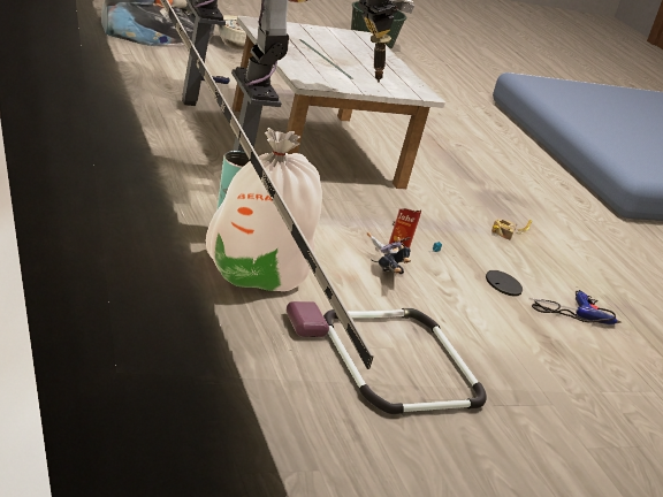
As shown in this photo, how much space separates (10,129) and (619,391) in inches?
68.46

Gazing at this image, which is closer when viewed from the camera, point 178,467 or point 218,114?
point 178,467

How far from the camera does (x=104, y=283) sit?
91.78 inches

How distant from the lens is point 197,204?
2774mm

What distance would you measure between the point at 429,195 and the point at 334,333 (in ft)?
3.159

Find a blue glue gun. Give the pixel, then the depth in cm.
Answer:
[583,310], 268.7 cm

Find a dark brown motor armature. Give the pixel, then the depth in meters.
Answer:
[379, 60], 2.833 meters

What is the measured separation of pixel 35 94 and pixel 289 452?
1666 mm

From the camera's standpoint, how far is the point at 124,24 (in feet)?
12.320

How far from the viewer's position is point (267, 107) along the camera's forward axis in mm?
3517

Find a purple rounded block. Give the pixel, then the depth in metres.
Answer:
[306,319], 2.324 metres

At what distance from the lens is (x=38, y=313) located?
217.4 centimetres

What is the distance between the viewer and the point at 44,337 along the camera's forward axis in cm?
210.6

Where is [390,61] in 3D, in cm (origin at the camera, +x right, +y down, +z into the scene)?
(18.2, -57.5, 326.7)

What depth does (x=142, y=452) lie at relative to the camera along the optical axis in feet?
6.140

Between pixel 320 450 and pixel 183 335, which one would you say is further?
pixel 183 335

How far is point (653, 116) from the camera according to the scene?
4001 mm

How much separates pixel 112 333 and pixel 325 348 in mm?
455

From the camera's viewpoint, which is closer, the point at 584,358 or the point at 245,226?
the point at 245,226

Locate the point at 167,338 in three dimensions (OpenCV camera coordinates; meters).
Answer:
(-0.338, 0.186, 2.199)
